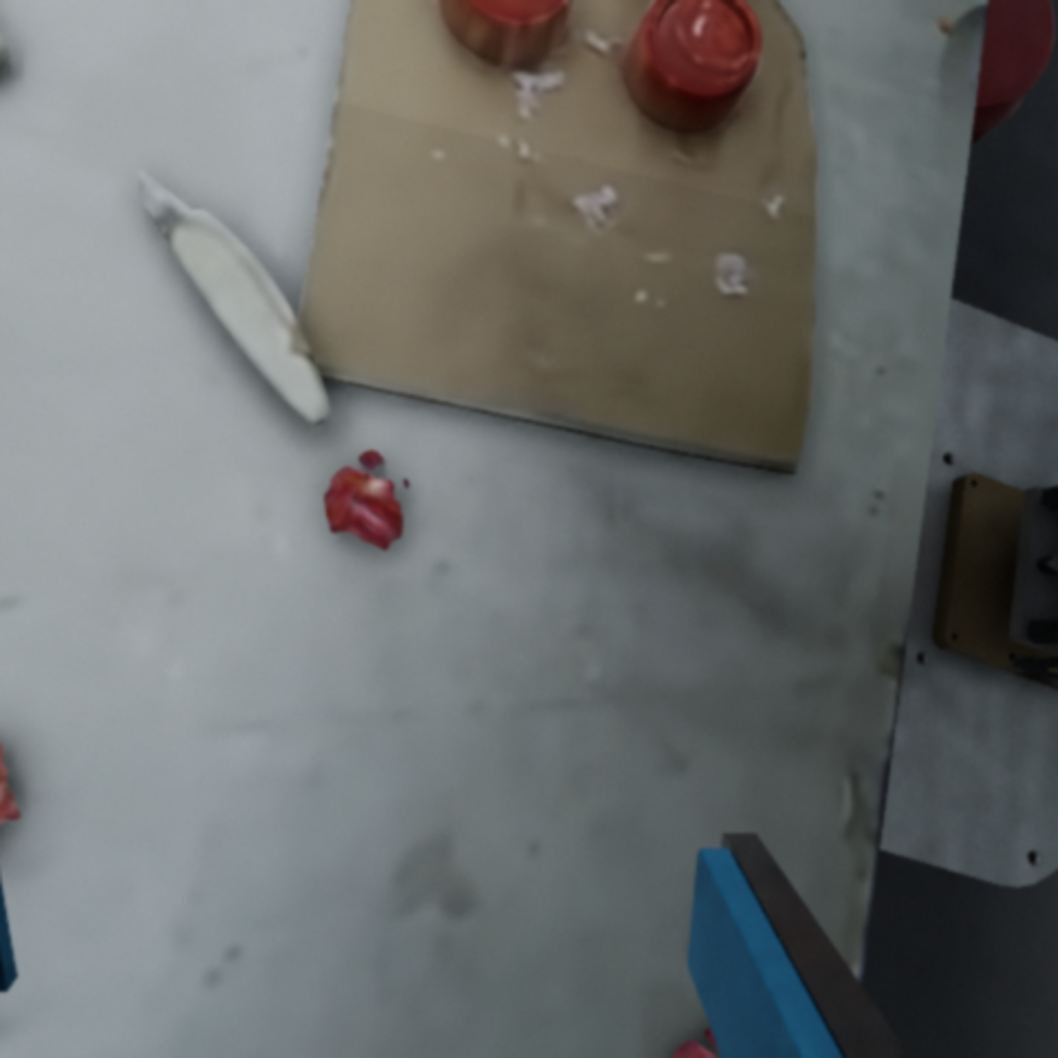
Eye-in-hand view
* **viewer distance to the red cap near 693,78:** 8.7 inches.
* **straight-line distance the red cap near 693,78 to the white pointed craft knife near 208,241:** 5.8 inches.
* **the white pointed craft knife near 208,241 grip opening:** 0.7 inches.
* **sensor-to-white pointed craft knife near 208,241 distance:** 7.6 inches.
